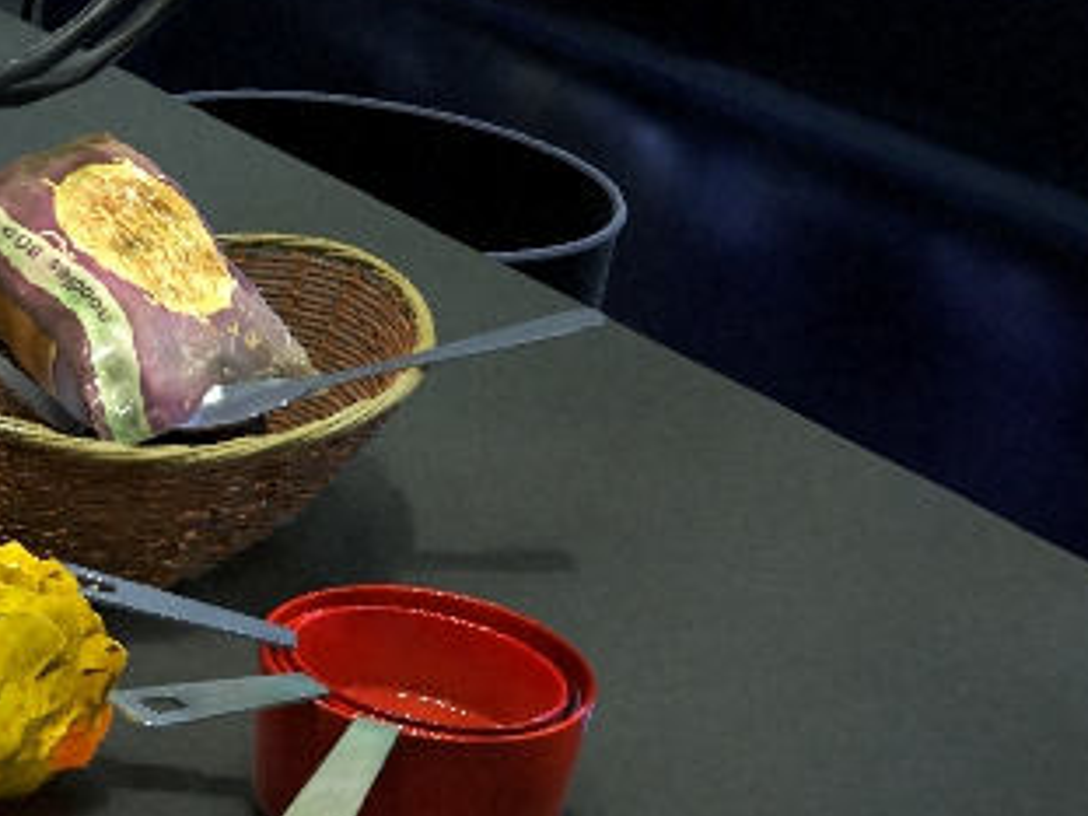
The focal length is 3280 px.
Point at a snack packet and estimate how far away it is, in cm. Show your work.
Position in the image: (43, 243)
Edges: (25, 366), (209, 226)
Size in pixels = √((209 − 25)² + (366 − 226)²) = 231 px
Real size ≈ 8.1 cm
Distance = focal length × real size / size in pixels = 3280 × 8.1 / 231 = 115.0 cm
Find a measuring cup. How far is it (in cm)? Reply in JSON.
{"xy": [477, 691], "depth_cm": 94.0}
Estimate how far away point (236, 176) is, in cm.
143.8
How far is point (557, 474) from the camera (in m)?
1.164
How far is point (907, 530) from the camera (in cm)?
115.3
